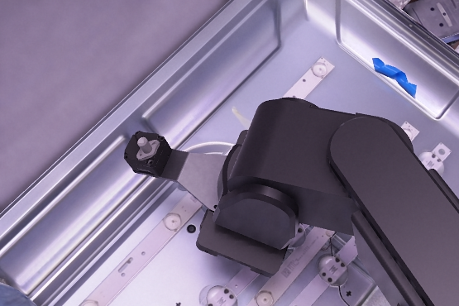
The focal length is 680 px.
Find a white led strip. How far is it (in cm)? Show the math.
Position in the image: (97, 303)
Opposite edges: (115, 266), (130, 280)
Size in pixels = √((130 - 115)² + (280 - 266)²) = 21 px
Physical size ≈ 1.8 cm
Distance from the camera = focal length × physical size / size in pixels = 680 × 1.8 / 21 = 58.3 cm
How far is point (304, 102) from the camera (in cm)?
43.9
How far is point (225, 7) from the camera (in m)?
0.658
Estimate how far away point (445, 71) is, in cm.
67.5
